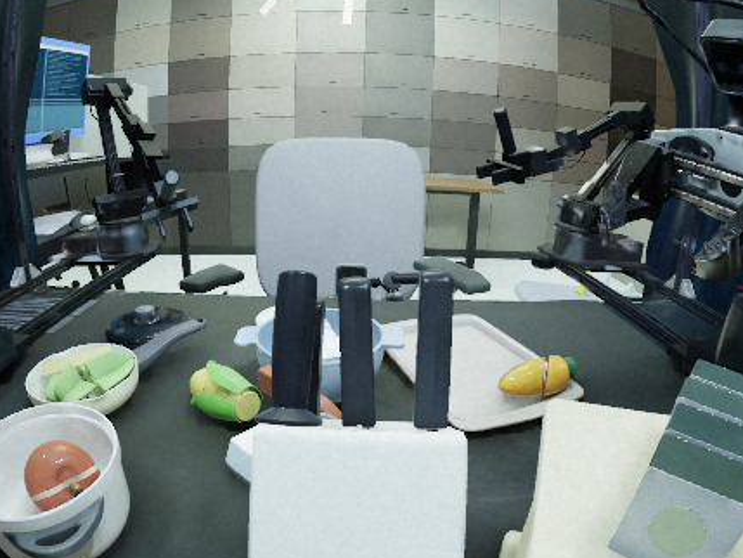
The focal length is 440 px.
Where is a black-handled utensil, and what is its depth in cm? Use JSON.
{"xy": [288, 326], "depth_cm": 14.7}
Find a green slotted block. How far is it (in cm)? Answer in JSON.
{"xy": [679, 534], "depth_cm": 8.9}
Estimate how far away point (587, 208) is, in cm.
77.8
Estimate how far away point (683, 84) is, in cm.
69.3
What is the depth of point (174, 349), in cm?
46.5
